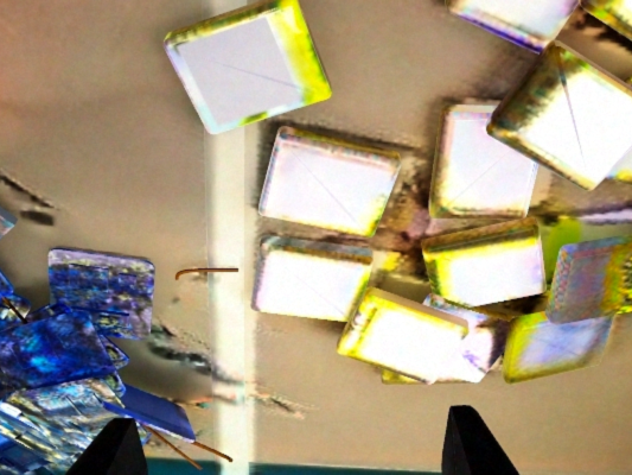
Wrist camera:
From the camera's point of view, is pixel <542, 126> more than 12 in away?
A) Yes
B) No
B
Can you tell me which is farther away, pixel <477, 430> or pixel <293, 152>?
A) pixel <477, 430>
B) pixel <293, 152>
B
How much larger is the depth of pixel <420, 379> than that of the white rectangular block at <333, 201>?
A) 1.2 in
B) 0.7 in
A
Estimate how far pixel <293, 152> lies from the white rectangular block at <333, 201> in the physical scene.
0.7 in
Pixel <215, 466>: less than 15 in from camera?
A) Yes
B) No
A
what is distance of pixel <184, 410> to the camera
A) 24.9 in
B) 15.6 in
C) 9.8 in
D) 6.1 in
C
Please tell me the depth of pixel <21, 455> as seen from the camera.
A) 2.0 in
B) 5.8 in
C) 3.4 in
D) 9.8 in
D
